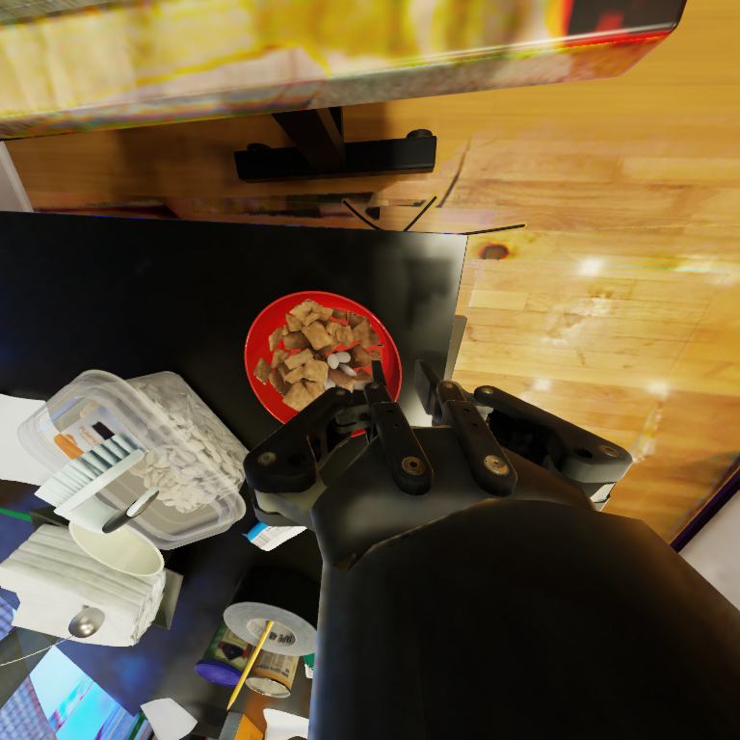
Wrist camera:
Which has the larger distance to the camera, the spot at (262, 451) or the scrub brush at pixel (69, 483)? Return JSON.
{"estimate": "scrub brush at pixel (69, 483)"}
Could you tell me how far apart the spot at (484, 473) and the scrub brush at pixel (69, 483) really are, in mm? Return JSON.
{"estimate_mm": 283}
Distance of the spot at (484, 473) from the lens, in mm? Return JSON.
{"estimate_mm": 70}
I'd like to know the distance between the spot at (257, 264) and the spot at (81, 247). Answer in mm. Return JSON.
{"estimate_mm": 162}
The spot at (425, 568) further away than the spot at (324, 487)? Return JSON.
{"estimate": false}
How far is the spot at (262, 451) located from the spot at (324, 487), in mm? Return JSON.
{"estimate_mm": 24}
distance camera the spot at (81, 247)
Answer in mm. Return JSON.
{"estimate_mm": 208}
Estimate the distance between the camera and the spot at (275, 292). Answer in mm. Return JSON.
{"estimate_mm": 203}
